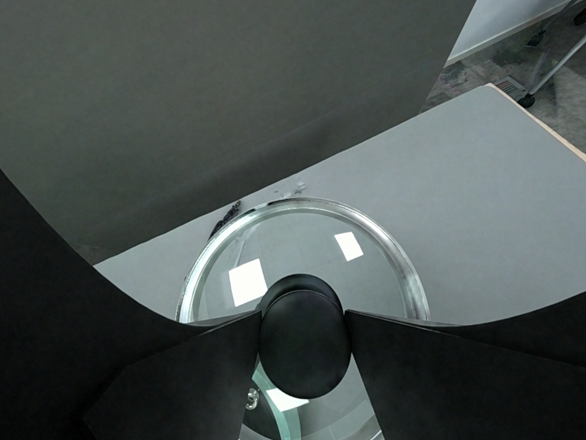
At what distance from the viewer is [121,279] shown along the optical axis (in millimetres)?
454

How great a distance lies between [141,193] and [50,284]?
40.08 inches

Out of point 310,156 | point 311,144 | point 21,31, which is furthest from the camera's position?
point 310,156

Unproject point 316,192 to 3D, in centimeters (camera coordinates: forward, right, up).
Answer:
(41.2, 5.3, 6.3)

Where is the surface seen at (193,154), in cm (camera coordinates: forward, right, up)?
(70.4, -39.8, 26.1)

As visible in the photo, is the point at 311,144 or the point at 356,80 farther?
the point at 311,144

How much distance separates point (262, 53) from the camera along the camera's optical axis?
496 millimetres

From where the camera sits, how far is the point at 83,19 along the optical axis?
339mm

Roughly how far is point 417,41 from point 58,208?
149.6 centimetres

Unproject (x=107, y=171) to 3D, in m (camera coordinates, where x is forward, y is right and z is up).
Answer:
(0.632, -0.671, 0.176)

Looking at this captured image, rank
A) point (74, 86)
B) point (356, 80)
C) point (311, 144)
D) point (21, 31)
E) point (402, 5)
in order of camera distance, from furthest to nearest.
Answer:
1. point (311, 144)
2. point (356, 80)
3. point (402, 5)
4. point (74, 86)
5. point (21, 31)

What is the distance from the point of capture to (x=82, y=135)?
19.94 inches

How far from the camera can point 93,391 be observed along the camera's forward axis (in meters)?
0.018

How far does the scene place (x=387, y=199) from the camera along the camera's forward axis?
376mm

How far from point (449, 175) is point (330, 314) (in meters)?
0.424

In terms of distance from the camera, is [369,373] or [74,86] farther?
[74,86]

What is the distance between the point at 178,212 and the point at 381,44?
1169 mm

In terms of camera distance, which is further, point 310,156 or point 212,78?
point 310,156

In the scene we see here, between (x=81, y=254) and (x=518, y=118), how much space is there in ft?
5.753

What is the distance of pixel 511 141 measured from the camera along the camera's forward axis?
35.8 centimetres

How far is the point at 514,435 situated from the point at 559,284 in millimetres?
467

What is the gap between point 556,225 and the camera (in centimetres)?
30.8

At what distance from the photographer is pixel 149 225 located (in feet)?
3.317
